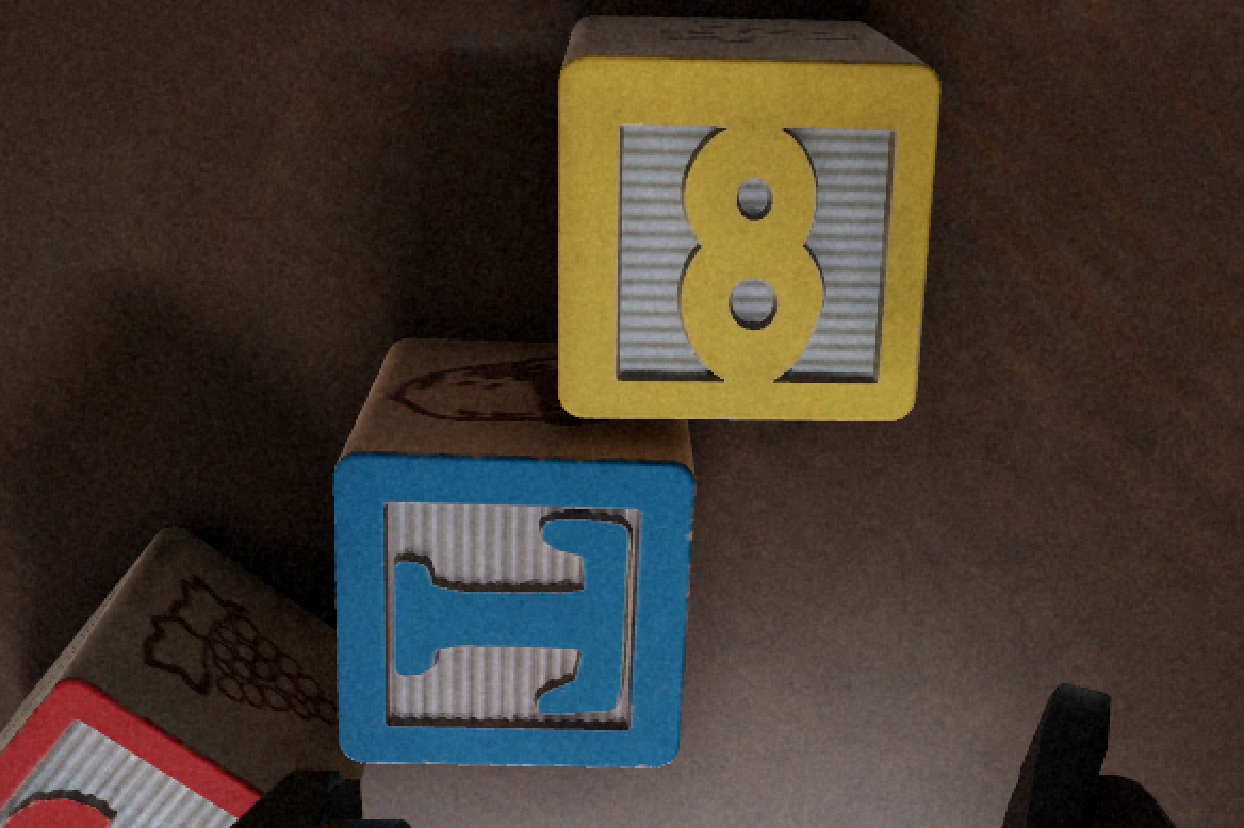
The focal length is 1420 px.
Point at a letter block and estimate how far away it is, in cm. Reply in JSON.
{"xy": [490, 569], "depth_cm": 12.2}
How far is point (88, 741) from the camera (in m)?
0.124
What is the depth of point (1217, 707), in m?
0.163
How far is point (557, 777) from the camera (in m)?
0.162
